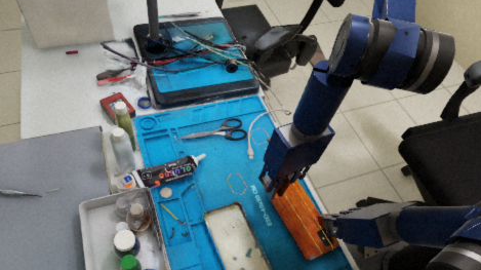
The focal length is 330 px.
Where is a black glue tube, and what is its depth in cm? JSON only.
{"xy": [152, 179], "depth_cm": 65.7}
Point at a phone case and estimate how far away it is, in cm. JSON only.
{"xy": [247, 256], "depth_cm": 59.4}
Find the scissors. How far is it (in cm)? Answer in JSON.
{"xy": [224, 127], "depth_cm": 75.2}
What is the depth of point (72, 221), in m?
0.610
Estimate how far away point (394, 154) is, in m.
1.816
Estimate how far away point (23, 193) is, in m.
0.627
